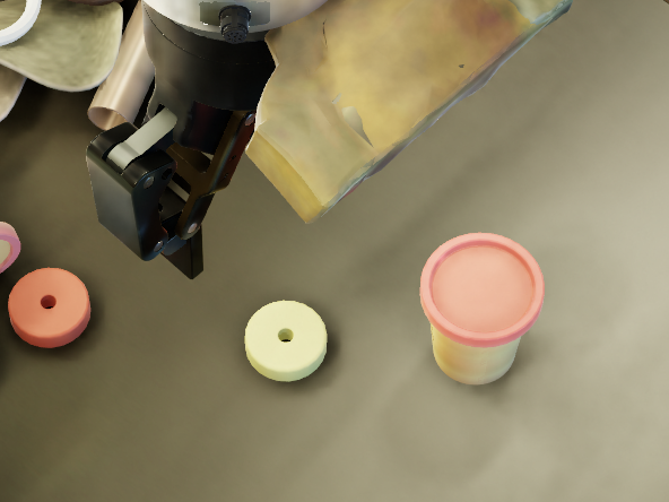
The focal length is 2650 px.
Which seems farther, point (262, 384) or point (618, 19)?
point (618, 19)

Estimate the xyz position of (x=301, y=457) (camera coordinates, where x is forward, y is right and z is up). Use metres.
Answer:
(1.180, -0.015, -0.092)

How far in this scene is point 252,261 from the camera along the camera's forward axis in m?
1.23

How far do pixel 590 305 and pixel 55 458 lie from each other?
25.4cm

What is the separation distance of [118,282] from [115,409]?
66mm

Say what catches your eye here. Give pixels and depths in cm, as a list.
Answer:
- small orange disc [27,312]: 120.3 cm
- small yellow disc [288,320]: 120.2 cm

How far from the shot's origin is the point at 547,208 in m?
1.25

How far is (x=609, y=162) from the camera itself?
1.26 meters

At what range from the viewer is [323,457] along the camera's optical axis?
118.0 cm

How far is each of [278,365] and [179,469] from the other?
6.5cm

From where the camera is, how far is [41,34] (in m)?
1.27

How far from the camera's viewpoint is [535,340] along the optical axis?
3.969 ft

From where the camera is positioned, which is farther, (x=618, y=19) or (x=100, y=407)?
(x=618, y=19)

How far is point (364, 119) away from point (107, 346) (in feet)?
1.03

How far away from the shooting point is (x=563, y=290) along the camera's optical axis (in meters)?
1.22

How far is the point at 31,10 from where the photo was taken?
1.26 metres

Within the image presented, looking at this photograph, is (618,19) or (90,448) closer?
(90,448)

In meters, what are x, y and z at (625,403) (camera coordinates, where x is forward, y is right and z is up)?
(1.194, 0.131, -0.068)
